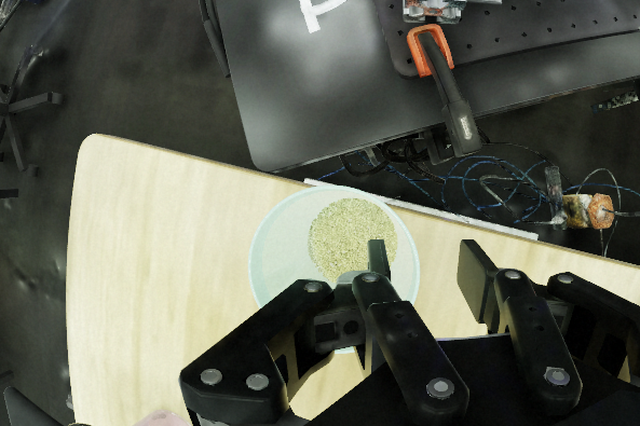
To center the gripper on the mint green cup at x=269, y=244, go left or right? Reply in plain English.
To bring the tool in line with the mint green cup at x=269, y=244, nudge it left.
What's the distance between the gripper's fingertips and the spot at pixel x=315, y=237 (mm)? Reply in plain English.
The Euclidean distance from the gripper fingertips to the spot at pixel x=315, y=237 is 90 mm.
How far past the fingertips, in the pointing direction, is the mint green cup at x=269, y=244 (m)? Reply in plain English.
The forward offset of the mint green cup at x=269, y=244 from the gripper's fingertips along the gripper's axis is 0.014 m.
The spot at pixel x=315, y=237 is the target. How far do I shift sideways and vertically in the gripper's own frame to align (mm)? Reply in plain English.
In the gripper's own frame, pointing the fingers straight at the spot at pixel x=315, y=237 calls for a shift of 55 mm left and 16 mm down.
